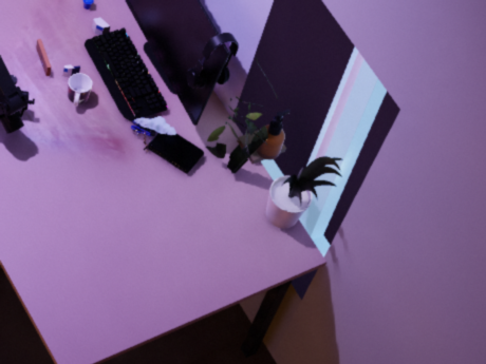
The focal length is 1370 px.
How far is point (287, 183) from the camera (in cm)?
442.8
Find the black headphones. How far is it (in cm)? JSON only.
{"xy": [193, 81], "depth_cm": 432.3}
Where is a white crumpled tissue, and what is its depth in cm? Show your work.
Position in the image: (162, 128)
Endpoints: (143, 118), (175, 130)
Span in the image = √((175 - 143)² + (130 - 118)²) = 34 px
True span ≈ 11.8 cm
Distance = focal length · true span / span in the image = 1370 · 11.8 / 34 = 475.5 cm
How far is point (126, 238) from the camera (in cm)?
431.0
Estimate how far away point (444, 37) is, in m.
3.489
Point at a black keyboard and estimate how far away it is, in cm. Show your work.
Position in the image: (120, 72)
Endpoints: (106, 86), (145, 64)
Span in the image = √((145 - 106)² + (86 - 64)²) = 45 px
True span ≈ 15.8 cm
Distance = focal length · true span / span in the image = 1370 · 15.8 / 45 = 481.0 cm
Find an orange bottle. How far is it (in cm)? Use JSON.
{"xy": [276, 137], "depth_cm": 449.6}
